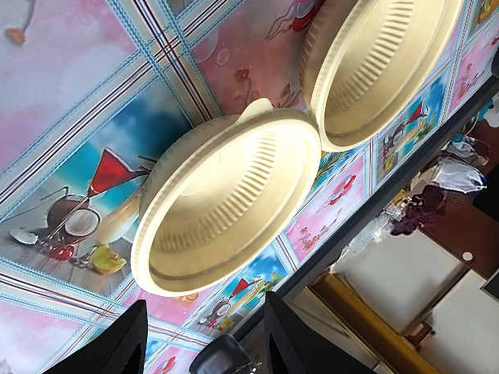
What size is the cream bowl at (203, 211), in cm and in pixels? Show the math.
True span ≈ 13.8 cm
Edges: (134, 280), (303, 111)
Span in pixels = √((303 - 134)² + (280 - 111)²) = 239 px
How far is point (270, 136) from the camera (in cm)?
30.4
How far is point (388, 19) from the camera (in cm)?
33.6
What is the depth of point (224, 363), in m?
0.537
